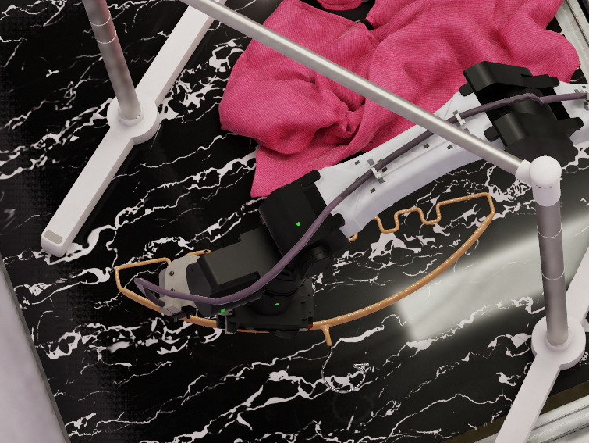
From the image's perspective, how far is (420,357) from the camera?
2413 mm

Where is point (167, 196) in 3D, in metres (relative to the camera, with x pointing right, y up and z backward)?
(-0.148, 0.029, -2.507)

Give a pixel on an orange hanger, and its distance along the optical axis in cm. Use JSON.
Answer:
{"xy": [381, 305], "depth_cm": 236.1}

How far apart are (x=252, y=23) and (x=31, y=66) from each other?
61.5cm

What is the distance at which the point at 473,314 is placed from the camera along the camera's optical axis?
95.40 inches

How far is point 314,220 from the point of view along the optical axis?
6.896 ft

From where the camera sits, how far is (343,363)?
2.419 m

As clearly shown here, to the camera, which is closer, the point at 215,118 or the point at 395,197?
the point at 395,197

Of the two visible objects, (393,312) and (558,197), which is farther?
(393,312)

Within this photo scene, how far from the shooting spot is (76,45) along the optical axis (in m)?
2.582

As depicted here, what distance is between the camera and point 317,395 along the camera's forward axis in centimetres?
241.0

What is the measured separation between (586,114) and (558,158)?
0.179 ft

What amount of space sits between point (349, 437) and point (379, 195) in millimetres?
393

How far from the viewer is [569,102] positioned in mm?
2184

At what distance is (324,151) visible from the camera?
8.179ft

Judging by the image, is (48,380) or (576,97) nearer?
(576,97)

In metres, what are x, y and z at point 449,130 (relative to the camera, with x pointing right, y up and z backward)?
(0.142, 0.083, -1.973)

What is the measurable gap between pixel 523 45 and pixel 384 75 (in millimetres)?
166
